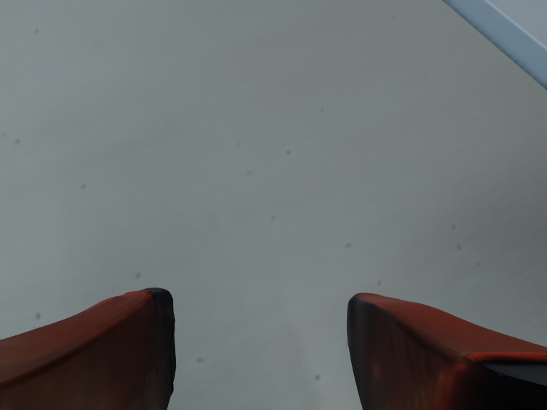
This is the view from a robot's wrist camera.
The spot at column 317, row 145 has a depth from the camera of 10in.
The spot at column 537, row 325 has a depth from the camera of 7in.
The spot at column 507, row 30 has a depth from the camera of 12in.
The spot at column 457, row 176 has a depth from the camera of 9in.
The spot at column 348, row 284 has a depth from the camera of 8in.
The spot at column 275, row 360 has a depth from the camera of 7in.
